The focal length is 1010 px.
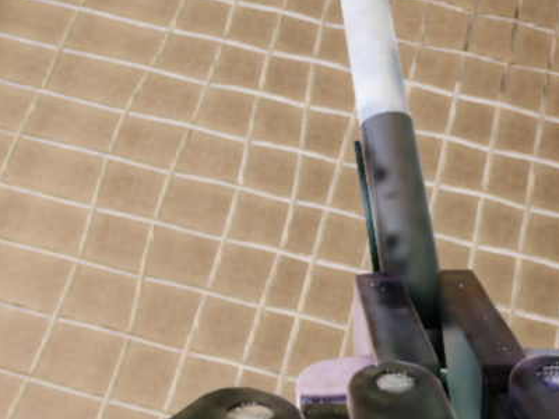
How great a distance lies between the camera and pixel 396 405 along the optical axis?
0.389 feet

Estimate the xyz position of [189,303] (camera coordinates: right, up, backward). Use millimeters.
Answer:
(-20, -21, -221)

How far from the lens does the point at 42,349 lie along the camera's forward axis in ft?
0.66

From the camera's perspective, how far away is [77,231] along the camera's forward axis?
0.745ft

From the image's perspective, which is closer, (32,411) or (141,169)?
(32,411)

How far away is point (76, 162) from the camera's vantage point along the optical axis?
23.5 centimetres

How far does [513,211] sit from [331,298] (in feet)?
0.16

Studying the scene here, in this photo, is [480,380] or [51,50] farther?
[51,50]

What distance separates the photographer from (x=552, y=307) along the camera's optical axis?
0.23 metres

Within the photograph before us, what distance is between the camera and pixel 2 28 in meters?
0.25

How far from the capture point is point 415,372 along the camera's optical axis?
126 mm

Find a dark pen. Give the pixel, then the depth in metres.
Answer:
(397, 180), 0.171 metres

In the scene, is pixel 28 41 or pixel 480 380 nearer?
pixel 480 380

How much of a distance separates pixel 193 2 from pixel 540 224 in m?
0.10

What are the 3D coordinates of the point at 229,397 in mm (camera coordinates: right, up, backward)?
(-6, -23, -122)

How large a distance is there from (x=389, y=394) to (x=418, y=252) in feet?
0.15

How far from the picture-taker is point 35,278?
221mm

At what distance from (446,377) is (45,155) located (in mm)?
119
